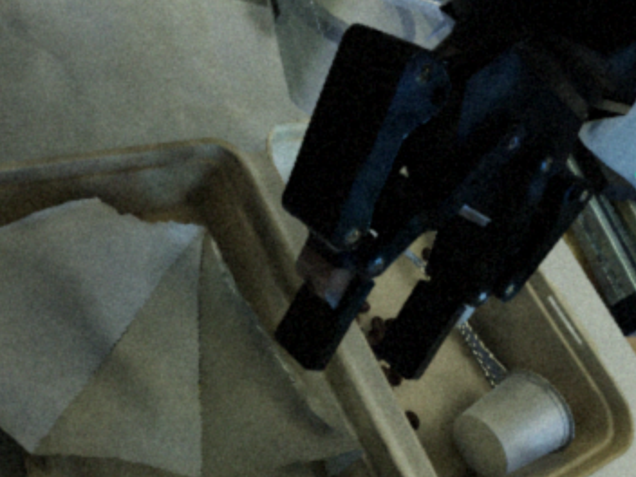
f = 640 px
**How far away does the coffee pod near x=488, y=425 sit from the point where this was shot? Report lengths in millimetres. Digits only.**
318

**Estimate how far from the lens the spot at x=203, y=374 is. Report lengths in millimetres. Digits only.**
261

**Give the 3D distance separating the spot at x=371, y=102 and the coffee pod near x=488, y=425. Report lengths in millimetres. Digits only.**
209

**The spot at x=557, y=223 is how far from the spot at x=219, y=389? Report lengths in millimetres. Digits only.**
152

**how far away is the spot at x=219, y=389 from the camera in this shot
Report lengths in millimetres. Digits only.**
253

